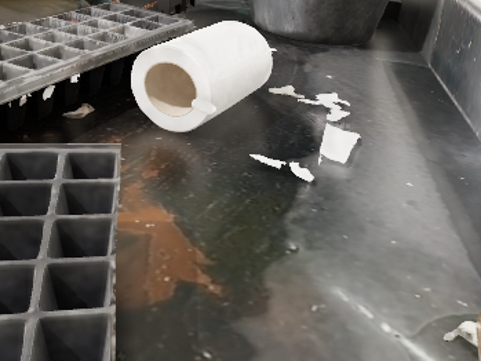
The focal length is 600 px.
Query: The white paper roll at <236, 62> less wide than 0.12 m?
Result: yes
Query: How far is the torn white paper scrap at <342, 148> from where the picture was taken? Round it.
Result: 0.44 m
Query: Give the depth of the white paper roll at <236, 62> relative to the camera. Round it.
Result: 0.44 m
